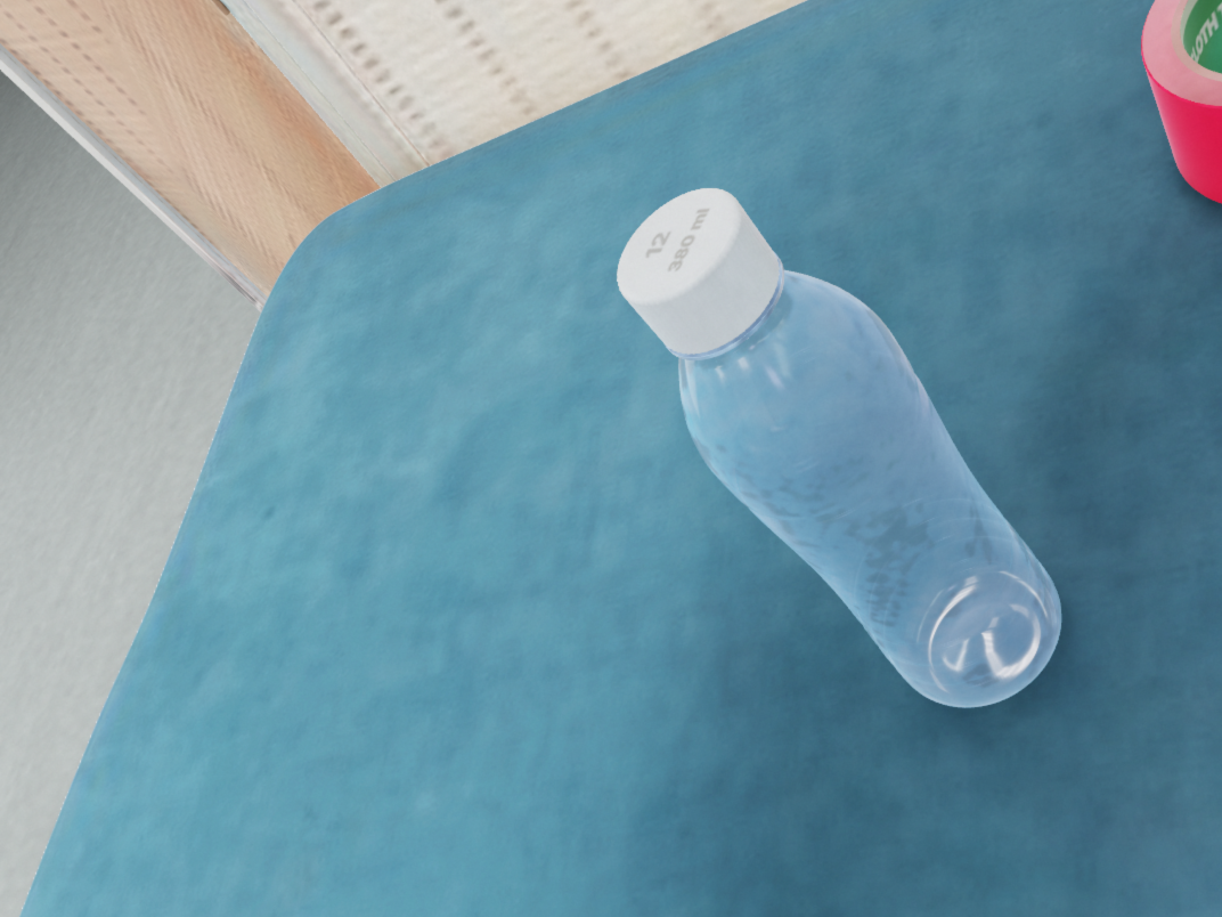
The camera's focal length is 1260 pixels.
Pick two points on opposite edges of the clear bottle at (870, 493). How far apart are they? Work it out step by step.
Real span ≈ 4.9 cm
Edge pixels: (799, 555), (946, 428)
Span in pixels = √((946 − 799)² + (555 − 428)²) = 194 px
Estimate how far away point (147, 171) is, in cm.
110.7
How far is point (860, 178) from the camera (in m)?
0.552
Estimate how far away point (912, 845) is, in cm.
38.7
